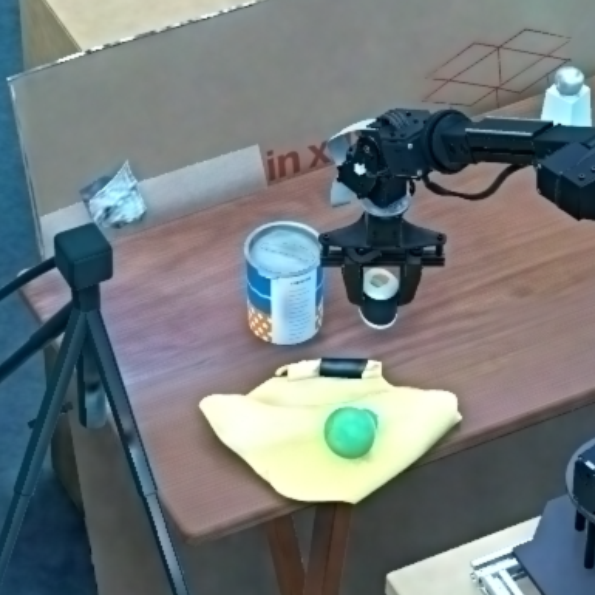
The 3D distance between the can seen at 285,309 and the sushi roll seen at 374,289 comes to 9 cm.
In this image, the depth of the can seen at 285,309 is roughly 252 cm.
The sushi roll seen at 374,289 appears at a camera distance of 246 cm.
Measured from the camera, the spot at 161,209 is 267 cm away.
